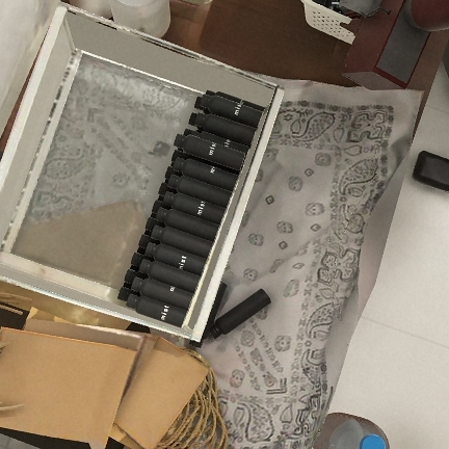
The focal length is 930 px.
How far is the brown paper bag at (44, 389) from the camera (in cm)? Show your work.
True span: about 11.2 cm
Opposite edges: (34, 434), (56, 336)
Apparent span = sqrt((56 - 34)^2 + (434 - 336)^2) = 100 px
Depth = focal length * true span / apparent span = 930 * 11.2 / 100 = 104.2 cm
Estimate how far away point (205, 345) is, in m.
1.175
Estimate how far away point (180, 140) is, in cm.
114.2
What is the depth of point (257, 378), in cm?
117.0
